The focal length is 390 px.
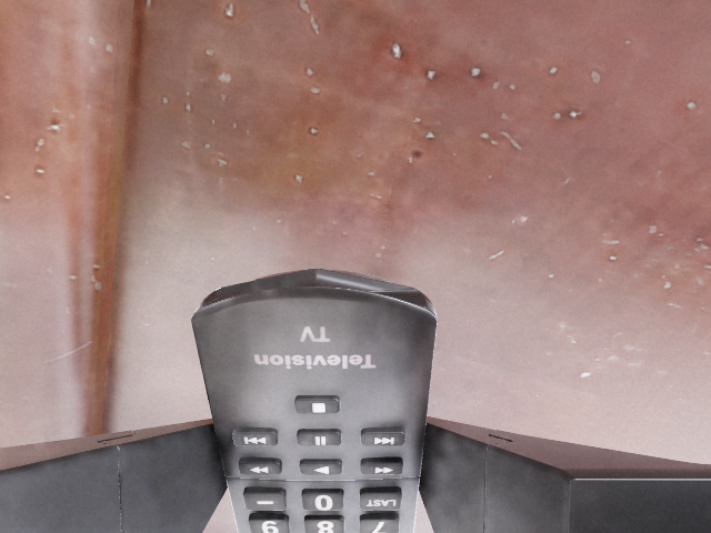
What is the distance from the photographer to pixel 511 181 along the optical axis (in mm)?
126

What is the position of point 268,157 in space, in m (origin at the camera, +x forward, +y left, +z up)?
(0.123, 0.028, 0.035)

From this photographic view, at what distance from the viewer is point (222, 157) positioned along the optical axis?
0.403ft

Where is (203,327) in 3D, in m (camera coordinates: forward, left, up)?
(0.078, 0.030, -0.012)

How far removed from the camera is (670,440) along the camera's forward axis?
178 mm

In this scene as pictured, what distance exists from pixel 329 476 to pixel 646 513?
0.228ft

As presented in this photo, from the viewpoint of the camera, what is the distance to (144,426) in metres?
0.174

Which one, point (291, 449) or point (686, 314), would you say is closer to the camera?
point (291, 449)

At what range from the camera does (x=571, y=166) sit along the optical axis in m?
0.124

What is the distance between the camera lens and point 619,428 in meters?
0.175

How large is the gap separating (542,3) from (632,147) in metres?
0.052

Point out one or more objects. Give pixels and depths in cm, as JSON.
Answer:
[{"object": "black remote control", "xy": [316, 440], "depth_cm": 8.8}]

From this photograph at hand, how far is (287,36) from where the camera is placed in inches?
4.28

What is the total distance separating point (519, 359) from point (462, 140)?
9.1cm

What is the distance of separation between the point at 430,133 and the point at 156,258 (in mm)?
103

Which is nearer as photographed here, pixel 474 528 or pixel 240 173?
pixel 474 528

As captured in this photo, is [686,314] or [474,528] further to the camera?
[686,314]

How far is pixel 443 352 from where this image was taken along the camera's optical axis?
0.156m
